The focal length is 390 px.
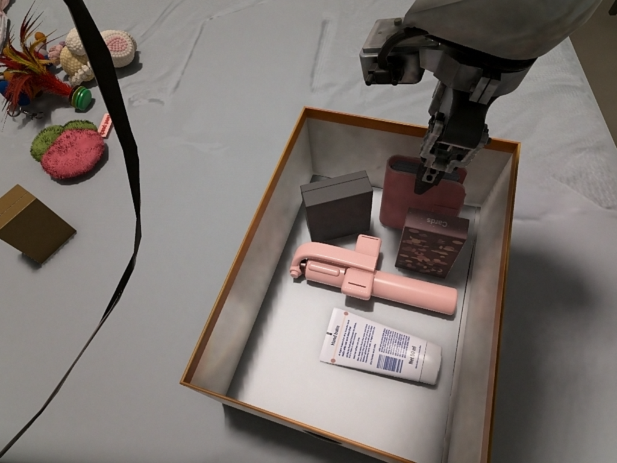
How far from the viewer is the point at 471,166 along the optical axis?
1.326 ft

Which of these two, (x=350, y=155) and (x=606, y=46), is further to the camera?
(x=606, y=46)

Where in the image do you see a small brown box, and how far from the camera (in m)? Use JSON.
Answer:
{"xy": [20, 220], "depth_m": 0.430}

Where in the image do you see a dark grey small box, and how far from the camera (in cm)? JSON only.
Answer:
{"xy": [332, 215], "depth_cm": 40.9}

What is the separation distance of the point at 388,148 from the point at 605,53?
1277 millimetres

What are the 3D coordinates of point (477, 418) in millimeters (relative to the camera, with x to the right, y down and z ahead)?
(121, 134, 277)

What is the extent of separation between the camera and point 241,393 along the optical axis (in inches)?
14.90

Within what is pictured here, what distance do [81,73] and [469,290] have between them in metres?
0.653

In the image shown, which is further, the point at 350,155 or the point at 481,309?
the point at 350,155

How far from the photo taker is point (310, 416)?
363 mm

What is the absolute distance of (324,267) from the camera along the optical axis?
0.404 m

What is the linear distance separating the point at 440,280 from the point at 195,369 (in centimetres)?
26.5

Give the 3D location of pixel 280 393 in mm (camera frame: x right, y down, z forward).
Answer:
(-27, 157, 376)

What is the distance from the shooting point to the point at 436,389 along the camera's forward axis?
365mm

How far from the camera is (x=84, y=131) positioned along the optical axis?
548mm

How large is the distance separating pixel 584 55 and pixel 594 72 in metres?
0.082

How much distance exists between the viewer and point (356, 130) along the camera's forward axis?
412mm

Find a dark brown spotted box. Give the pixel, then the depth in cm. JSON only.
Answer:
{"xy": [425, 254], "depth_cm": 38.3}

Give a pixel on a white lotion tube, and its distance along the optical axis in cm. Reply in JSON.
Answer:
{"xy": [377, 348], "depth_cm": 37.1}

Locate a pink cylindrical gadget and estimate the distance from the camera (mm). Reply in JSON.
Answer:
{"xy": [431, 296], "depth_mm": 383}

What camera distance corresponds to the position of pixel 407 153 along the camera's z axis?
417mm

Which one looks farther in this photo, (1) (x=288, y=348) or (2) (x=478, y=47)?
(1) (x=288, y=348)
